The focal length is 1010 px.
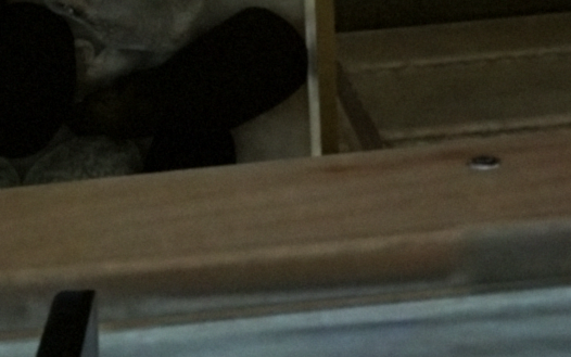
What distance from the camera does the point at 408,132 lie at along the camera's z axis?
91.4cm

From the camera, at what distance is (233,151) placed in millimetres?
772

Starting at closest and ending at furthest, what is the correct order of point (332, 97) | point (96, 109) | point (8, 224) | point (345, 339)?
1. point (345, 339)
2. point (8, 224)
3. point (332, 97)
4. point (96, 109)

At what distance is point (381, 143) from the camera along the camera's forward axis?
2.883 feet

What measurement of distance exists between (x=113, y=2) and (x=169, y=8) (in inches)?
1.58

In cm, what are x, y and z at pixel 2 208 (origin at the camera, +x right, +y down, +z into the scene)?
(-13.6, 1.5, 48.3)

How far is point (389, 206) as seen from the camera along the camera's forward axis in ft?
1.456

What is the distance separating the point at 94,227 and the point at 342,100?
23.07 inches

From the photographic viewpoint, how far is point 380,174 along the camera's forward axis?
0.483m

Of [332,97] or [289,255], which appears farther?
[332,97]

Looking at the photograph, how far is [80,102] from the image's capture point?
2.522 ft

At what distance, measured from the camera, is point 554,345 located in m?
0.346

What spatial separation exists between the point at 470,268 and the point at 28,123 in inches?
15.78

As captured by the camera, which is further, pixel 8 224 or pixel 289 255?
pixel 8 224

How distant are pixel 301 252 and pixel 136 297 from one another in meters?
0.071

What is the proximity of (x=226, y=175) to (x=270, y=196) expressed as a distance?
42 millimetres

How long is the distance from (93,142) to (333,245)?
1.266ft

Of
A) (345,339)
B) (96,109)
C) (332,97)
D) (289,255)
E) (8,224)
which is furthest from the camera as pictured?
(96,109)

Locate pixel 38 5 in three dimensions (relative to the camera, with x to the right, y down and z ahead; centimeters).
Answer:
(-17.8, -12.5, 72.2)

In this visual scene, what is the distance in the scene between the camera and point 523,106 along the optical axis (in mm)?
958

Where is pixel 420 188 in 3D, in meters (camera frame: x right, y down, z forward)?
(0.061, 0.004, 0.462)

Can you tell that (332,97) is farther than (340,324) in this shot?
Yes

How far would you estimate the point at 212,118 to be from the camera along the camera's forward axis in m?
0.728
